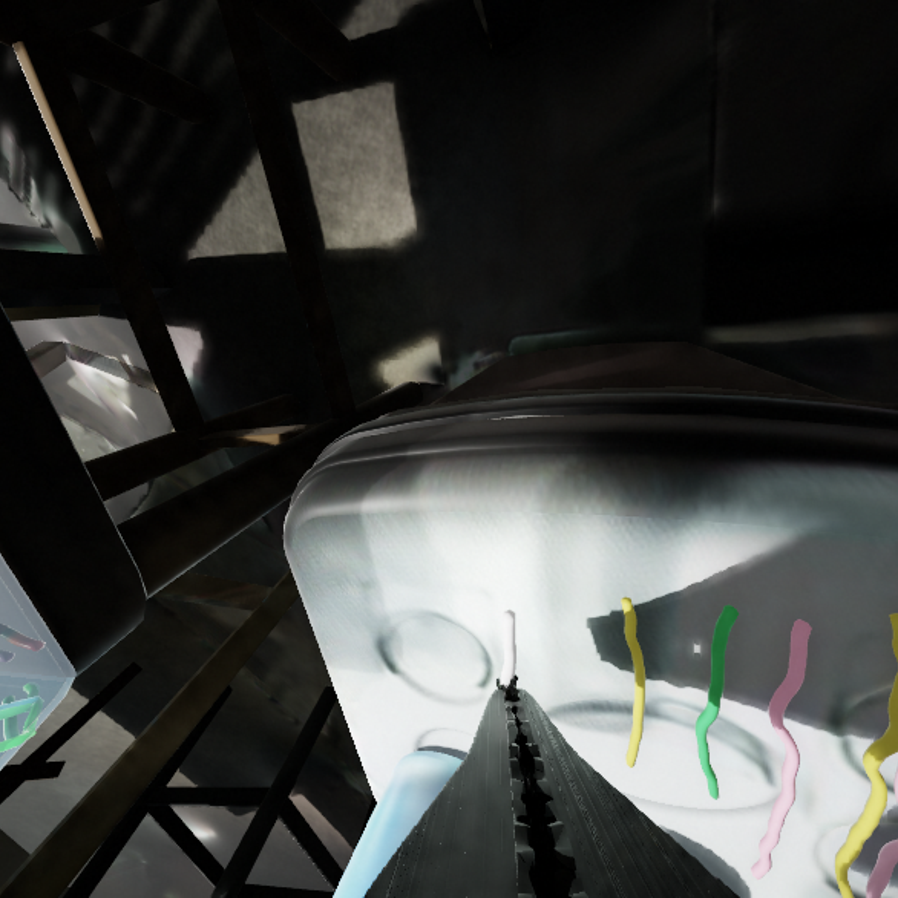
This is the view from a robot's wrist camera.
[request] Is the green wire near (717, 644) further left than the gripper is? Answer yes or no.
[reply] no
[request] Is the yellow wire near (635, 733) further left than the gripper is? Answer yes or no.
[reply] no
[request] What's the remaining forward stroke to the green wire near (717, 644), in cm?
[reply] 0.6 cm
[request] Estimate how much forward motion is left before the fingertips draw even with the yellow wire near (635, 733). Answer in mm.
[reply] 25 mm
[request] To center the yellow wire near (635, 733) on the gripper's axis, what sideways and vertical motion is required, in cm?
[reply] right 4.3 cm / down 2.8 cm
